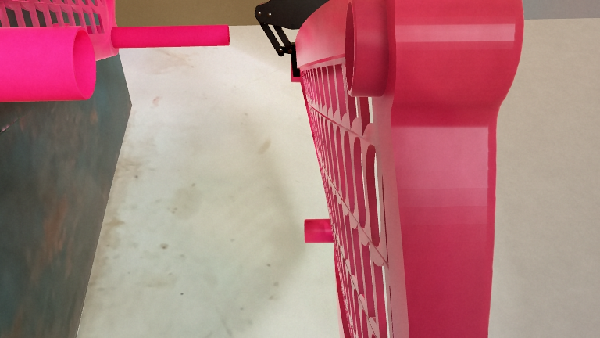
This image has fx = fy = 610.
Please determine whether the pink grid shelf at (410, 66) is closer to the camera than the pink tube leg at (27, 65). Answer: yes
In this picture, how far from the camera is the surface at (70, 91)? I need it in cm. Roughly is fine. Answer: 21cm
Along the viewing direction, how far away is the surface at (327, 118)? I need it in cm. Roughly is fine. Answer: 37cm
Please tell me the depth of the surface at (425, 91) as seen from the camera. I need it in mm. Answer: 169mm
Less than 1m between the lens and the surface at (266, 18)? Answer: yes
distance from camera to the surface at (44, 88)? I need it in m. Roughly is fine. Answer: 0.21m
